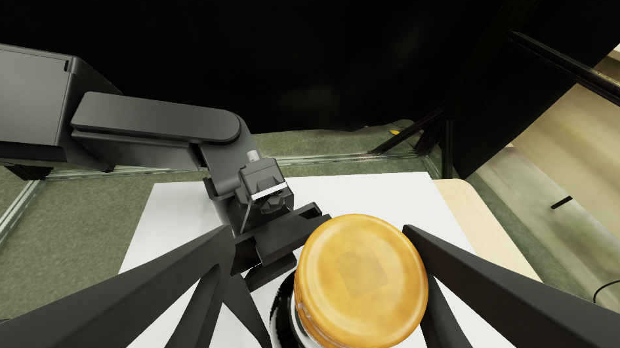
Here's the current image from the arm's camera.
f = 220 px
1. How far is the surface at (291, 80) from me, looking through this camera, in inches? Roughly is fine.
Its depth is about 46 inches.
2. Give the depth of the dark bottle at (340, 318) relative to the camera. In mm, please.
It's 62 millimetres away.
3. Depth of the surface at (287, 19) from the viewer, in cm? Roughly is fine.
Around 95 centimetres.
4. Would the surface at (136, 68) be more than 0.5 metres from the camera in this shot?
yes
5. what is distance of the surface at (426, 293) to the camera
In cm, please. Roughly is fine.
The depth is 6 centimetres.
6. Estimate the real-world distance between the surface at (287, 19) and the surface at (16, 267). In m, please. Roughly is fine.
My estimate is 1.42 metres.
